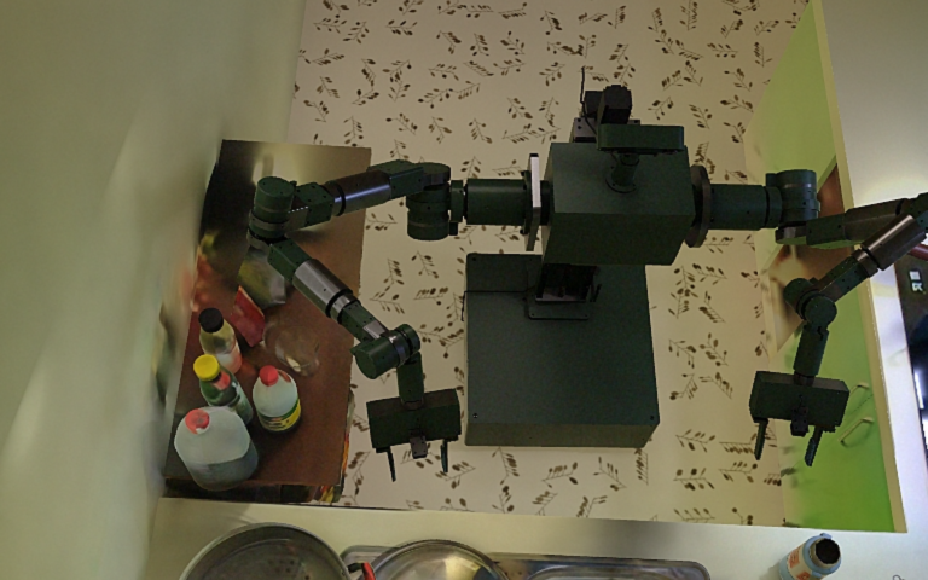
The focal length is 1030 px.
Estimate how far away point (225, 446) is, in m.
1.87
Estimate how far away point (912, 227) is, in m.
1.72
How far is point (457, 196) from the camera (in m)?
2.01
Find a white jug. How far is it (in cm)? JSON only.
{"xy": [220, 463], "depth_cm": 189.9}
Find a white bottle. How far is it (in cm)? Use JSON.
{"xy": [271, 402], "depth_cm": 193.8}
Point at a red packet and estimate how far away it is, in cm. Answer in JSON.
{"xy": [241, 312], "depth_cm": 212.8}
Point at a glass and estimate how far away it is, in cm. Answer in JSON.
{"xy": [296, 338], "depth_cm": 215.7}
